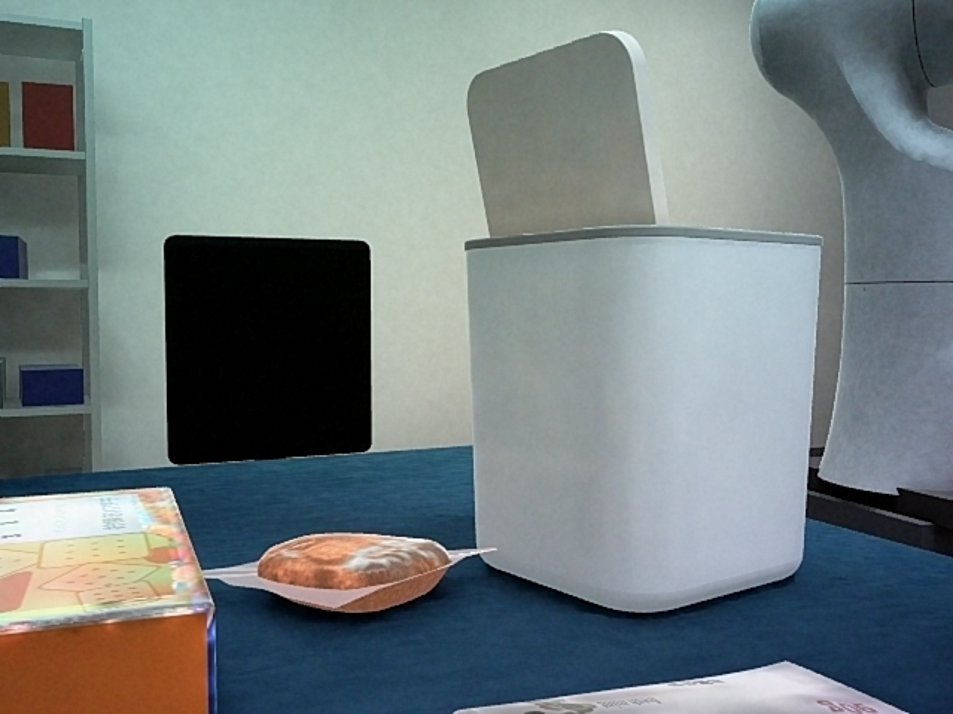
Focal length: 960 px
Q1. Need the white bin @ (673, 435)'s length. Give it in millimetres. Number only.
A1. 231

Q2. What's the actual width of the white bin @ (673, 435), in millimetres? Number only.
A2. 164

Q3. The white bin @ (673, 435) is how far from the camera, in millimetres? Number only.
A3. 402

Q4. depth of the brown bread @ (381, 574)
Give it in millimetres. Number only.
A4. 408

